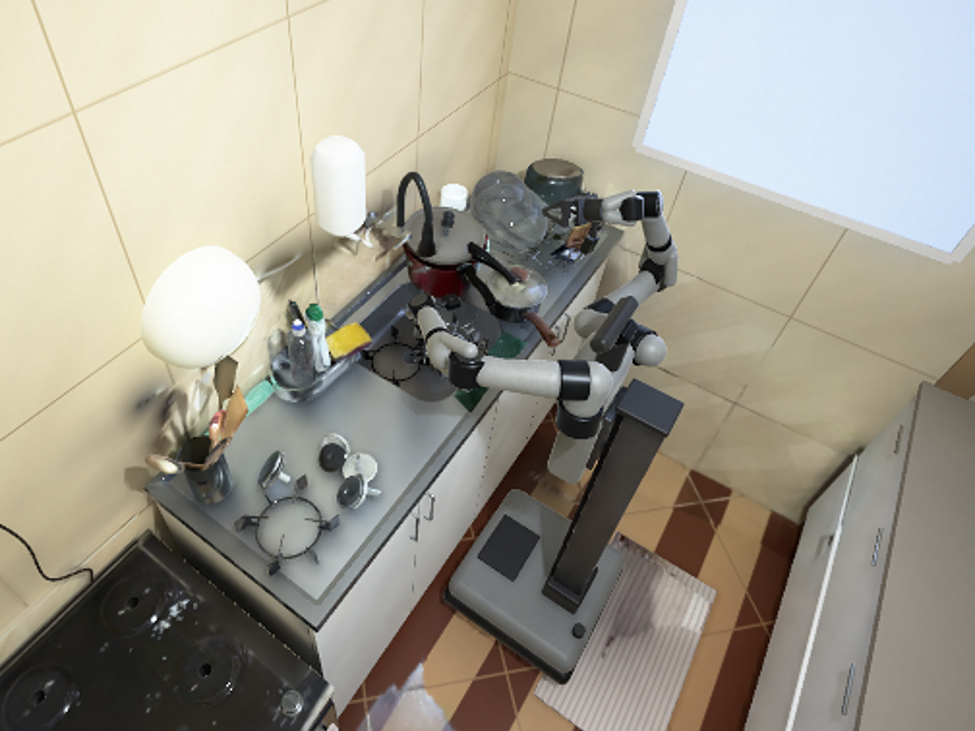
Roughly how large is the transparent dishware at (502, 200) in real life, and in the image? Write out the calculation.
Real size ≈ 18.7 cm
Edge pixels: (470, 200), (531, 200)
Size in the image = 531 - 470 = 61 px
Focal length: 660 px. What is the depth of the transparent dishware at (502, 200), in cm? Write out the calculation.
Depth = focal length * real size / size in the image = 660 * 18.7 / 61 = 202.3 cm
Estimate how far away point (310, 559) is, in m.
1.454
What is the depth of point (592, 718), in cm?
214.3
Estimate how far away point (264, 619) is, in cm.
166.7
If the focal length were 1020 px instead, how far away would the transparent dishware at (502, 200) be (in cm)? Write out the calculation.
Depth = focal length * real size / size in the image = 1020 * 18.7 / 61 = 312.7 cm
